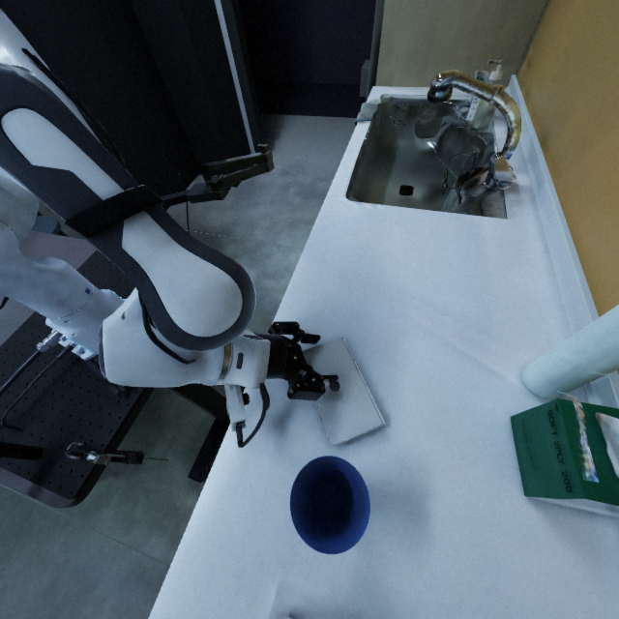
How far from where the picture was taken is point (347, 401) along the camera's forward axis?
1.537 ft

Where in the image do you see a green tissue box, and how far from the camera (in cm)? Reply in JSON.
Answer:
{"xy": [582, 471], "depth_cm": 31.1}

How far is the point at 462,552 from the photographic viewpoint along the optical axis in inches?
14.47

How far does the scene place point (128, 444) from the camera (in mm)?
1281

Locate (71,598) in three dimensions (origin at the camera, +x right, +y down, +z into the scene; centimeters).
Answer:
(-89.0, 107.8, 99.5)

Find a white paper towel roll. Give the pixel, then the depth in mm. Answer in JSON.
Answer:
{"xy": [578, 356], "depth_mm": 377}

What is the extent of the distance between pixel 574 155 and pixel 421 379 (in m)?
0.723

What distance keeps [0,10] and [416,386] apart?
0.649 meters

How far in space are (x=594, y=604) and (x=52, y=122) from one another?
0.746 meters

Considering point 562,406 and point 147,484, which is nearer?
point 562,406

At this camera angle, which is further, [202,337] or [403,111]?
[403,111]

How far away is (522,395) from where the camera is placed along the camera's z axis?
47.6cm

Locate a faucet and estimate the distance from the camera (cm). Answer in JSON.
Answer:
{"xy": [496, 172], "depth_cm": 72.3}

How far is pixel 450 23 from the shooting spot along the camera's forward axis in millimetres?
1102

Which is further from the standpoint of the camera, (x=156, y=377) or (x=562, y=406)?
(x=562, y=406)

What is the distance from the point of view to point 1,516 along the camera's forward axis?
3.783 ft

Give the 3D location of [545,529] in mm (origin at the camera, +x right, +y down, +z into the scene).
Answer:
(331, 310, 375)

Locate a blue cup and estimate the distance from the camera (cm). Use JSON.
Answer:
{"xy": [324, 505], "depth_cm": 40.4}

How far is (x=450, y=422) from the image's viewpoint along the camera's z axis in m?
0.460

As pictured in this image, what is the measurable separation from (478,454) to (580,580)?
0.165 m

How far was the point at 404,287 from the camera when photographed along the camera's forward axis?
625 millimetres
